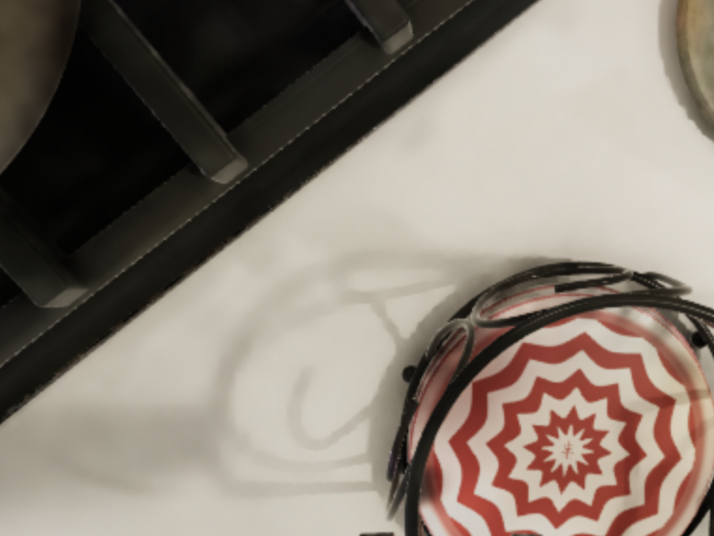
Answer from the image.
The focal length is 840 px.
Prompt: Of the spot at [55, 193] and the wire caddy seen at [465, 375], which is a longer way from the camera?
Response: The more distant is the spot at [55, 193].

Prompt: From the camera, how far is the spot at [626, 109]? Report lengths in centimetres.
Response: Maybe 26.6 centimetres.

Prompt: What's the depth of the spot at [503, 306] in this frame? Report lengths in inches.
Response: The camera is 10.3 inches from the spot at [503, 306].

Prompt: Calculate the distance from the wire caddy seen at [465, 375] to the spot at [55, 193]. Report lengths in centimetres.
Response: It comes to 16.3 centimetres.

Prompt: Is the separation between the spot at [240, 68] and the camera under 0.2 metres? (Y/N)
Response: N

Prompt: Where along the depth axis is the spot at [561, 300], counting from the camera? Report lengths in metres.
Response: About 0.256 metres.

